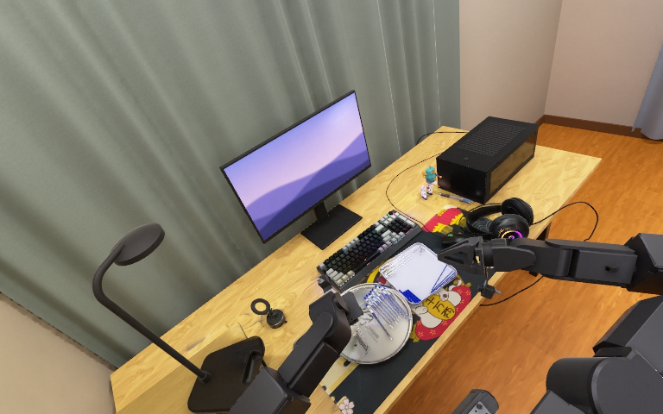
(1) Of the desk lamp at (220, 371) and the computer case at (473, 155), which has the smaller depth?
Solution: The desk lamp, by the look of it.
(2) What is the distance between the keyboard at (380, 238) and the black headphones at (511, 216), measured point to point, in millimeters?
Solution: ~419 mm
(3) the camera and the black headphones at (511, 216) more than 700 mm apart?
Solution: yes
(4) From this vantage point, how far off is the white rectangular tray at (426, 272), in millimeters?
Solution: The white rectangular tray at (426, 272) sits about 1008 mm away.
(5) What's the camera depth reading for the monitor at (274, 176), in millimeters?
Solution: Approximately 1048 mm.
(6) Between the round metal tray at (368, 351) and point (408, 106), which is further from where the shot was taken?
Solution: Point (408, 106), by depth.
